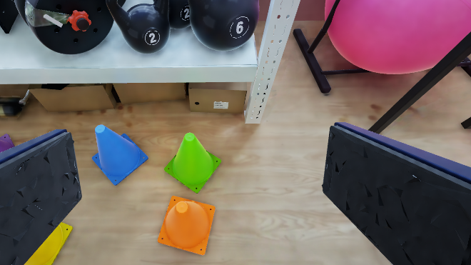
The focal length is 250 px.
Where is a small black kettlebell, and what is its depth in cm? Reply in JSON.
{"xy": [150, 18], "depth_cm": 59.1}
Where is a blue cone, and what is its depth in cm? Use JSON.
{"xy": [123, 161], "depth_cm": 72.3}
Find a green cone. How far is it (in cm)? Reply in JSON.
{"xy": [198, 171], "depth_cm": 69.9}
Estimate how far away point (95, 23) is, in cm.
61.7
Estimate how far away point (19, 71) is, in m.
0.645
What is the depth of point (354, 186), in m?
0.072
